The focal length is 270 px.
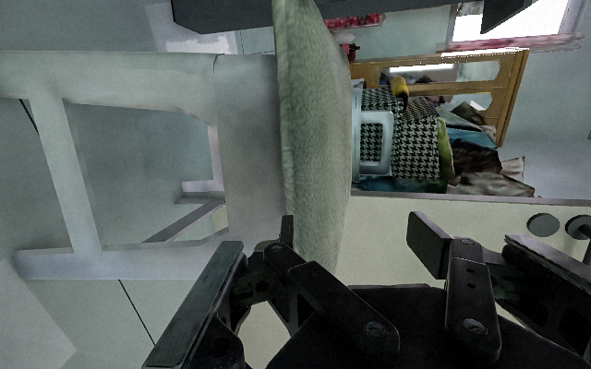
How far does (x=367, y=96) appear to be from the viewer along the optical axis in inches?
45.83

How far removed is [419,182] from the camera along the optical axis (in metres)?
1.142

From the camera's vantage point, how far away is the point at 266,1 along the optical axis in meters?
0.602

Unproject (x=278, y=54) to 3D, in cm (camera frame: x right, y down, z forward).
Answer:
(-1.3, -10.1, 20.9)

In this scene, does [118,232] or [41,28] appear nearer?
[41,28]

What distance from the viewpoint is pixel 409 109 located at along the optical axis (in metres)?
1.170

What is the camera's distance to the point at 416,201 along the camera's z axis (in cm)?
67.9

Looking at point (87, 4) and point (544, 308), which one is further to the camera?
point (87, 4)

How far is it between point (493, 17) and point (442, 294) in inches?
28.68

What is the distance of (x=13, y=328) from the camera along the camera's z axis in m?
0.384

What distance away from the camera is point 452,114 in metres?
1.807

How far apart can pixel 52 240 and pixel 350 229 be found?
0.633 m

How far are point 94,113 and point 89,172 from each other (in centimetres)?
10.8

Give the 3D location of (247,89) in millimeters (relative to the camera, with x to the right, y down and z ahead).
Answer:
(-47, -93, 263)

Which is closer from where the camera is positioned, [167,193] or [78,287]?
[78,287]

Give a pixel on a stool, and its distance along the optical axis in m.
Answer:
[247, 198], 0.295 m

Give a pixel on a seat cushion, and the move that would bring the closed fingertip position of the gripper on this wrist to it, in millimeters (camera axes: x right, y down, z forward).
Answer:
(302,107), offset (-28, -87, 47)

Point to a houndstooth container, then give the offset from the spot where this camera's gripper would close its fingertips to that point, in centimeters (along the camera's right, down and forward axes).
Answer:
(414,158), offset (44.9, -13.1, 92.0)

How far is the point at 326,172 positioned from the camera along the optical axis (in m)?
0.266

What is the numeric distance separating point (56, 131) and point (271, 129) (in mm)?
255
